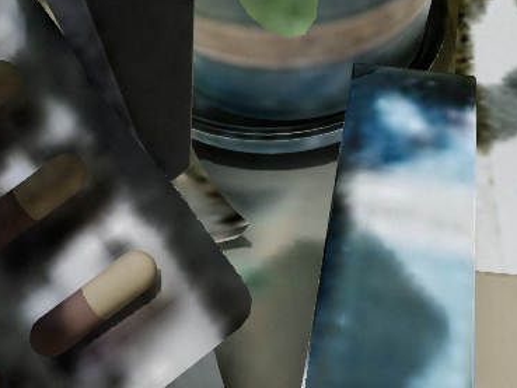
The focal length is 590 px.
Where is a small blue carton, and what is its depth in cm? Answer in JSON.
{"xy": [415, 238], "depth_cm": 16.9}
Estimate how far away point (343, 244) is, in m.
0.17
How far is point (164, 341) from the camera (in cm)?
7.9
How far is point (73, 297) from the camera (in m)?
0.08
